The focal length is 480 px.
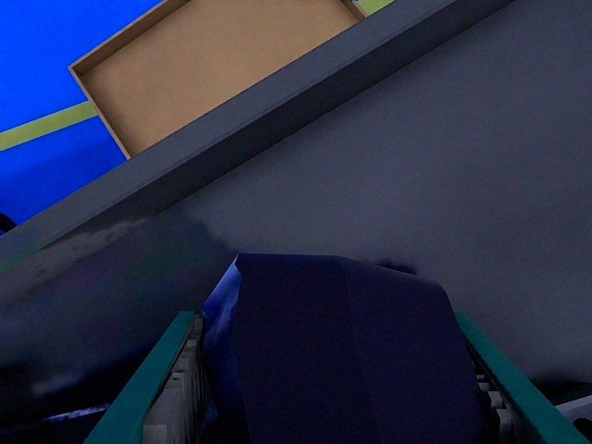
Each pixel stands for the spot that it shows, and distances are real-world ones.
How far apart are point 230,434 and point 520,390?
0.054 metres

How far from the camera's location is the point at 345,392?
8.5 cm

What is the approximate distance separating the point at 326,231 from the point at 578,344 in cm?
12.0

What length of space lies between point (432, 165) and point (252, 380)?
0.170 m

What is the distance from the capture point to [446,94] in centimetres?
23.6

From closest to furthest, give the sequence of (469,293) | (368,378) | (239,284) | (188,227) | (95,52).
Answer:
(368,378), (239,284), (469,293), (188,227), (95,52)

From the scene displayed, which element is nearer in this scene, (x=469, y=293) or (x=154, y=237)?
(x=469, y=293)

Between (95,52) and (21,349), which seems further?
(95,52)

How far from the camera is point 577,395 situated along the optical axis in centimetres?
18.0

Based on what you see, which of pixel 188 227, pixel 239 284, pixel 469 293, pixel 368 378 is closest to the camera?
pixel 368 378

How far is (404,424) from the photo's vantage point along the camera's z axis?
0.268 ft

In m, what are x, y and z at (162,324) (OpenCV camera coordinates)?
(-0.064, 0.049, 0.228)

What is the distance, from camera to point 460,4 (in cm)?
21.2

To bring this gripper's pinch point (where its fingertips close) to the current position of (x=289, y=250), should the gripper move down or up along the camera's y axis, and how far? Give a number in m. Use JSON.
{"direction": "up", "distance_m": 0.022}

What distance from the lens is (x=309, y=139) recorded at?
0.239 metres

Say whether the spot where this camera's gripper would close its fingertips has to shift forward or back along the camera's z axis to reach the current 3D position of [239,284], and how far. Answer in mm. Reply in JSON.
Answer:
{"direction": "back", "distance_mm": 18}

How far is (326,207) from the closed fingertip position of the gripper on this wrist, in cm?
11.3

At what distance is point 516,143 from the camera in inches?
8.94

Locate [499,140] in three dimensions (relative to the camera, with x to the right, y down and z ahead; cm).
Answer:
(9.7, -3.9, 22.8)

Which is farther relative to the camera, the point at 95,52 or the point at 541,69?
the point at 95,52

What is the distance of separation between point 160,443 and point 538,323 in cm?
18.2

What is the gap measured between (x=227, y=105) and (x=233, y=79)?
484mm

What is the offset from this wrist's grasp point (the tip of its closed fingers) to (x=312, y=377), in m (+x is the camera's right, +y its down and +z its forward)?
(-0.003, -0.007, -0.039)

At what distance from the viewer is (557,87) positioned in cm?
23.0

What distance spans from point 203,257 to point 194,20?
1.838 ft

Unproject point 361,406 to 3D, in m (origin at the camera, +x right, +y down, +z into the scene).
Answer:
(0.011, 0.032, 0.083)

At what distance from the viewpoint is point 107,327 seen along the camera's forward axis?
23.1cm
